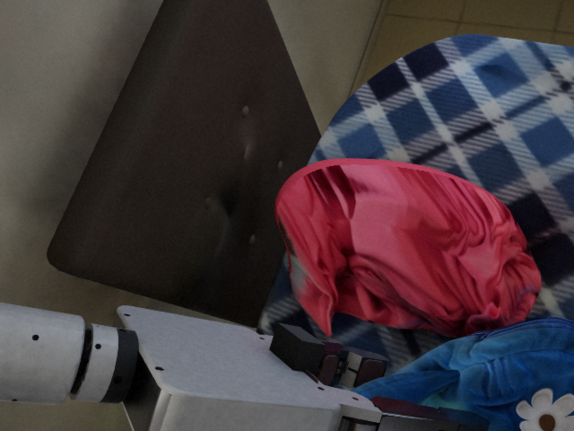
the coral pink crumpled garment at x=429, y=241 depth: 556 mm
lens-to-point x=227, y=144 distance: 689 mm
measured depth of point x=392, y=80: 674 mm
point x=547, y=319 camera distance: 473 mm
